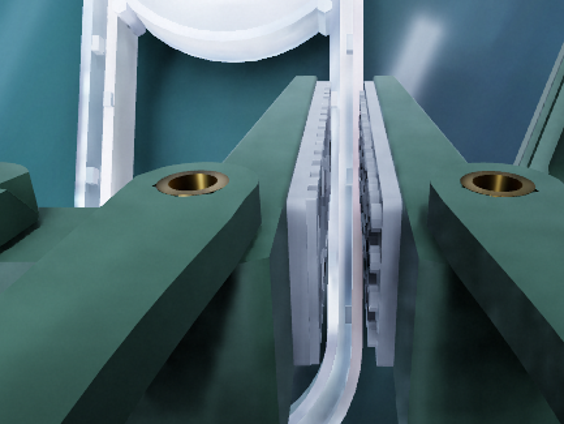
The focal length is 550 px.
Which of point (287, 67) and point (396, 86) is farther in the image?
point (287, 67)

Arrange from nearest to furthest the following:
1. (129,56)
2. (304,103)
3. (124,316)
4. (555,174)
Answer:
(124,316) < (304,103) < (129,56) < (555,174)

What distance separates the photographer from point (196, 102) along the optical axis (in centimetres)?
15.7

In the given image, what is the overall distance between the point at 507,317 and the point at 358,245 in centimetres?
8.6

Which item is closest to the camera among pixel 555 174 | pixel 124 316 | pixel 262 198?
pixel 124 316

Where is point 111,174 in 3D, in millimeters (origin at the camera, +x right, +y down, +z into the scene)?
(-38, -8, 126)

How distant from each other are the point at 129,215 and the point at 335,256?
8.0 centimetres

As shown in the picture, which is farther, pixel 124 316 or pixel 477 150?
pixel 477 150

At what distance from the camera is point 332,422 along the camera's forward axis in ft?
0.372

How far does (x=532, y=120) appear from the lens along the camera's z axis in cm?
14.6

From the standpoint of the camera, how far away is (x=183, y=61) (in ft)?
0.521

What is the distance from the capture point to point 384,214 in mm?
56

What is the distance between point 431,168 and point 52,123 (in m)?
0.130

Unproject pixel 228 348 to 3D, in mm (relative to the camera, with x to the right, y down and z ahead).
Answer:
(-4, 12, 47)

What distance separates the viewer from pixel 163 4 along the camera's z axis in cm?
13.7

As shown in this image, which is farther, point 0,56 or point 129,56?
point 0,56

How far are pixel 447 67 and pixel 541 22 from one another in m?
0.029

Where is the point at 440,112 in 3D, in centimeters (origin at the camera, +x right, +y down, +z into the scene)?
(4.4, -2.7, 14.9)

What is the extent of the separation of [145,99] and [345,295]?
0.265 feet

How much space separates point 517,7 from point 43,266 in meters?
0.152

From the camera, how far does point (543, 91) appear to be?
14.6cm

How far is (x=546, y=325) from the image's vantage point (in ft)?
0.087

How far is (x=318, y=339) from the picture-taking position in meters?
0.064
